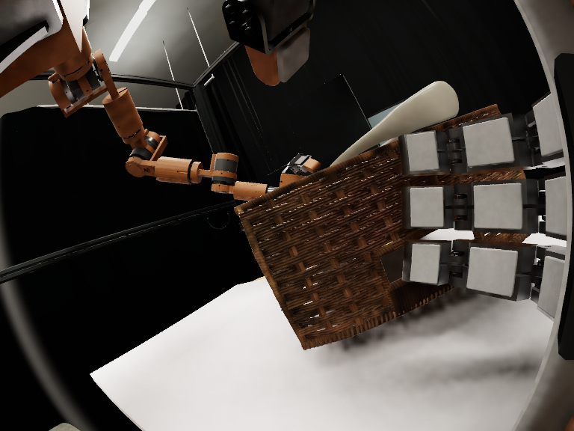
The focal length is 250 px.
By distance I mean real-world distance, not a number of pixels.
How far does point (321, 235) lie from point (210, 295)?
158.2 centimetres

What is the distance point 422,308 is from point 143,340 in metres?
1.34

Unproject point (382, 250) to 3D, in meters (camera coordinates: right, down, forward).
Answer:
(0.070, 0.026, 0.177)

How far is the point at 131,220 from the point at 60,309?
0.66m

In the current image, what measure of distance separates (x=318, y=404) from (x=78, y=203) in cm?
141.6

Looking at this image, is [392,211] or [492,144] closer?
[492,144]

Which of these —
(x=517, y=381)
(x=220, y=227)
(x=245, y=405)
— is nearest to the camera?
(x=517, y=381)

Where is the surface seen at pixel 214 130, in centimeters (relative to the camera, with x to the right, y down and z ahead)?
(-48.1, -56.0, 156.3)

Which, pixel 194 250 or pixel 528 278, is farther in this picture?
pixel 194 250

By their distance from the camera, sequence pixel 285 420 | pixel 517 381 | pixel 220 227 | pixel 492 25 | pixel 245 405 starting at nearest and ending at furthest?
pixel 517 381
pixel 285 420
pixel 245 405
pixel 492 25
pixel 220 227

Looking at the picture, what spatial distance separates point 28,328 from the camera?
69.3 centimetres

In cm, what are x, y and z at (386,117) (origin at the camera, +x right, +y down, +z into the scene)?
(8.3, -8.1, 18.9)

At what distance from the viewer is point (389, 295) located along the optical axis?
0.17m

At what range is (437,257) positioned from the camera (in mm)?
143

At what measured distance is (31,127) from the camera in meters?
0.81

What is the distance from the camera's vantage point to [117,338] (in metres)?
0.98

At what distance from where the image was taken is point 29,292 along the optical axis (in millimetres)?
684

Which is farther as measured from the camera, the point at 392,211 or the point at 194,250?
the point at 194,250

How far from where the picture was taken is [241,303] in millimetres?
533

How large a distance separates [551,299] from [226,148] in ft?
5.74

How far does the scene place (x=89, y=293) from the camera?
94.1cm

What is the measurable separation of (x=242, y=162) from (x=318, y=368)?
5.015 ft

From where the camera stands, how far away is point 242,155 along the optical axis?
5.224ft
